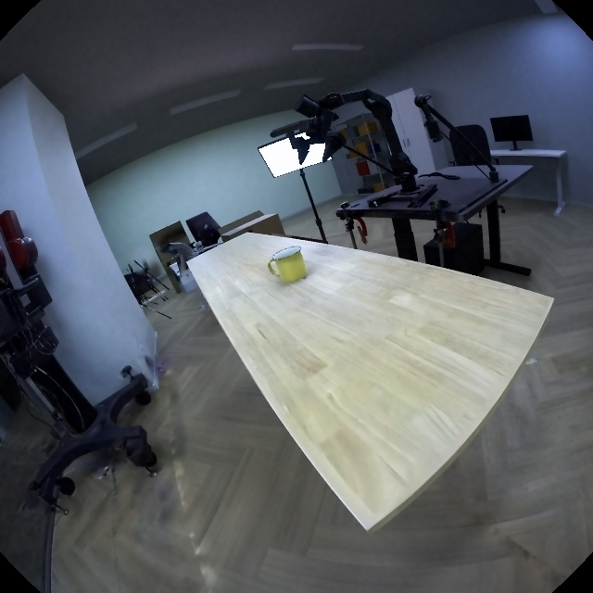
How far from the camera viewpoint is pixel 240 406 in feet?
4.534

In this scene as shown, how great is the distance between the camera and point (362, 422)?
12.90 inches

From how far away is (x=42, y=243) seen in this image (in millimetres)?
1140

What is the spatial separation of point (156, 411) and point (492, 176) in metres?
2.307

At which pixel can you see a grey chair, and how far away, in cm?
(179, 248), 235.6 cm

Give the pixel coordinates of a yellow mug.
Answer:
(286, 266)

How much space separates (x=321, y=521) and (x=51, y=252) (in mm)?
2012

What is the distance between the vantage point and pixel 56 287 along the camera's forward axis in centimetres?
125.4

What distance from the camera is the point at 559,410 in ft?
2.127

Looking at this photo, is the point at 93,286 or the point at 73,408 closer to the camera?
the point at 73,408

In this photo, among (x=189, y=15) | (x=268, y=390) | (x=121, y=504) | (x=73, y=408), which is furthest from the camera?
(x=189, y=15)

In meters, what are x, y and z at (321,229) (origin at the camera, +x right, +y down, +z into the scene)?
(0.149, -0.407, 1.596)

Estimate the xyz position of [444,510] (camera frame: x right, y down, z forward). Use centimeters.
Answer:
(48.6, 70.3, 59.4)

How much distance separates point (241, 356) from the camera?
0.563 meters

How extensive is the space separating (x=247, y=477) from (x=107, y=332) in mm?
1303

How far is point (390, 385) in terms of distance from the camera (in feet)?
1.197

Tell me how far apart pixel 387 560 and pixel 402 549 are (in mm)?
57

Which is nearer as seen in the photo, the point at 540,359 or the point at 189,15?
the point at 540,359

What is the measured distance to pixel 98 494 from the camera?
0.942 meters
